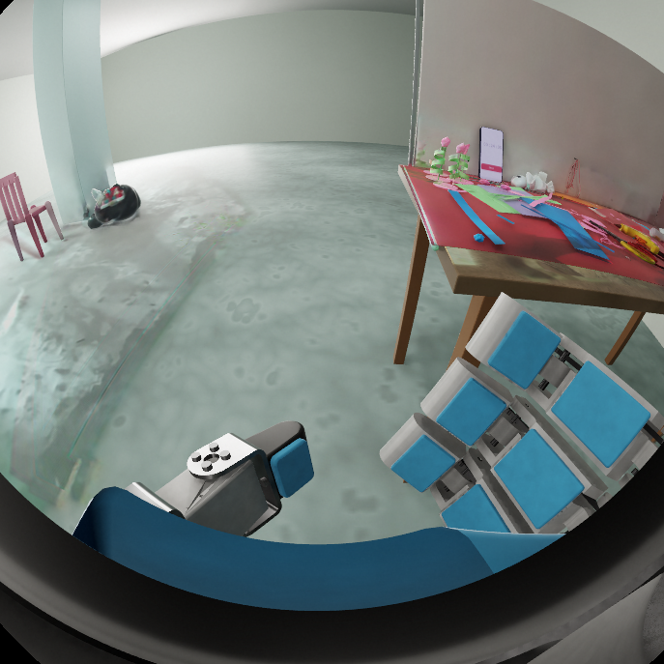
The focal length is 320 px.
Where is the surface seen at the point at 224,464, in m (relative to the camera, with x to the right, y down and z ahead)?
(-0.037, 0.045, 0.098)

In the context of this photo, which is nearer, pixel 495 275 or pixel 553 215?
pixel 495 275

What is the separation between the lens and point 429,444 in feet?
0.382

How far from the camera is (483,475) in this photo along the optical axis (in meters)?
0.110

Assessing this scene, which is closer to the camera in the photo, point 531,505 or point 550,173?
point 531,505

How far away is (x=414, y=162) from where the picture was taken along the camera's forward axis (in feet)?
2.514

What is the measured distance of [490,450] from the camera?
0.111 meters

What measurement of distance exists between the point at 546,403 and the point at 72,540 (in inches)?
4.97

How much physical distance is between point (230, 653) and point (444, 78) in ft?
3.134

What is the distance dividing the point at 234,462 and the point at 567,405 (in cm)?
11.5

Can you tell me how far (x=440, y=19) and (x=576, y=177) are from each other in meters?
0.629

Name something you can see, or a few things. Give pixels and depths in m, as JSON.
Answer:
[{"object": "green paper sheet", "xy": [489, 198], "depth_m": 0.589}]

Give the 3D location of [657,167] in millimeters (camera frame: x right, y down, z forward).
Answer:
(1176, -582, 587)

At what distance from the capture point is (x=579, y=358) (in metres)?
0.088

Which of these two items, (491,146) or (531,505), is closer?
(531,505)

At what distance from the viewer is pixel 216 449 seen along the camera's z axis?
0.106m

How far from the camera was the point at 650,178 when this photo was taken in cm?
62.1

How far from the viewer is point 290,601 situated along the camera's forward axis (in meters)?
0.019
